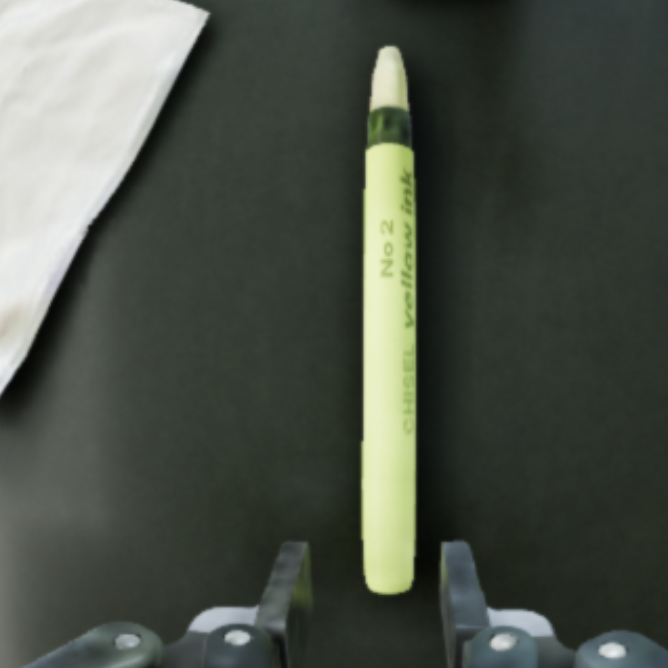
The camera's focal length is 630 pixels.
Input: How far is the surface at (215,110) from where the picture was taken (centimeters)? Just the number.
Output: 18.9
Input: What's the depth to the yellow green highlighter at pixel (387,345) (centimeters)? Just the number.
Output: 16.2
Input: Is the surface at (391,475) nearer the camera than the surface at (47,150) is? (Y/N)
Output: Y
Input: Along the viewing direction, how far away is the surface at (410,76) (centimeters)? Just the number.
Output: 18.3
Input: Find the real distance, not the image one, between the yellow green highlighter at pixel (387,345) and the surface at (255,406). (in centimeters) Just the number.
Output: 4.4
Input: Quick one: depth of the surface at (196,11) (centimeters)? Just the number.
Output: 18.9
